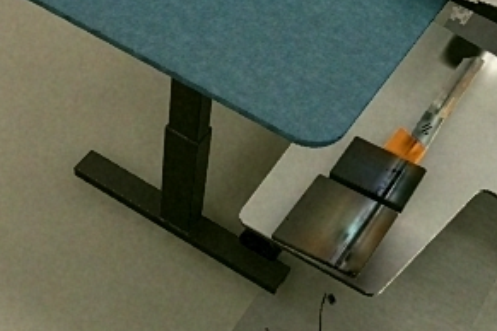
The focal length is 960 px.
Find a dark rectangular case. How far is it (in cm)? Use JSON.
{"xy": [349, 217], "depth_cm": 207.2}
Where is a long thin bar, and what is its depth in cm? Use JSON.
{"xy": [456, 91], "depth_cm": 232.3}
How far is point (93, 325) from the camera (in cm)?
205.9
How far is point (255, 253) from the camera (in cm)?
218.4
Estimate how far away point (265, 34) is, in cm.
159.6
